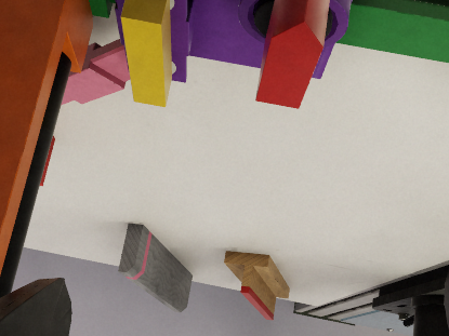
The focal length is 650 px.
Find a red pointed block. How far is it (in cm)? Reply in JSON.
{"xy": [289, 64], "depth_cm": 17.9}
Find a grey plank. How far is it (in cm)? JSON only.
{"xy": [170, 287], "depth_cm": 65.8}
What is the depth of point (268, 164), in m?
0.394
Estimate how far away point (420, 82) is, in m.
0.280
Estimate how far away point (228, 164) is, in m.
0.404
